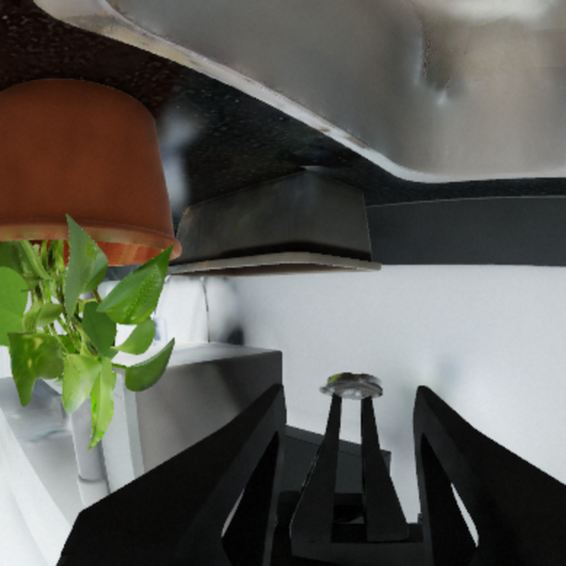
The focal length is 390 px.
(1) Report the depth value at the large terracotta pot at (41,144). Give it in cm.
Solution: 19.0
(2) how far is it the large terracotta pot at (41,144) to the dark rectangular planter at (296,240)
Give it in cm.
Solution: 27.2
(3) Pick the farther one: the dark rectangular planter at (296,240) or point (264,29).
Solution: dark rectangular planter at (296,240)
(4) Is point (121,189) nearer the camera than point (520,146), or is it the reverse?
Solution: point (121,189)
(5) Can you estimate how far point (137,288) is from point (371,77) (cm)?
Solution: 28.5
